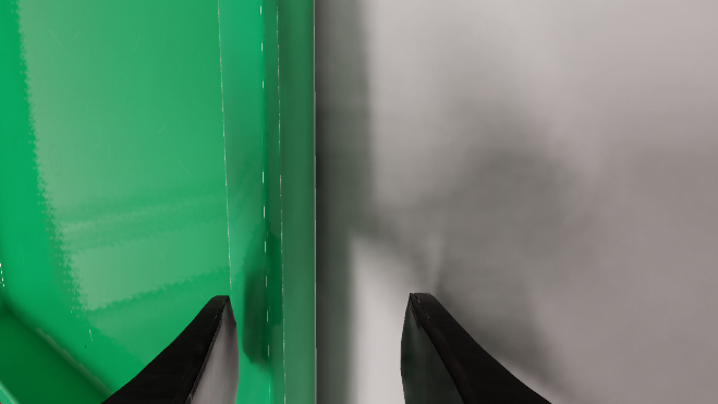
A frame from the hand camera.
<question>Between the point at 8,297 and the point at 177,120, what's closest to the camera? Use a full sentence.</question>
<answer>Checking the point at 8,297 against the point at 177,120, the one with less depth is the point at 177,120.</answer>
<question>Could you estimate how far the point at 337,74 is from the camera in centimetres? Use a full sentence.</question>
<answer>Relative to the camera, the point at 337,74 sits at a depth of 13.8cm.</answer>
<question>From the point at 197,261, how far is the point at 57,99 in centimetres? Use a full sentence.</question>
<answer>From the point at 197,261 to the point at 57,99 it is 11.4cm.</answer>
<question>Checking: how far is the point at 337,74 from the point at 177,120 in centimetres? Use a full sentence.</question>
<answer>The point at 337,74 and the point at 177,120 are 7.1cm apart.</answer>
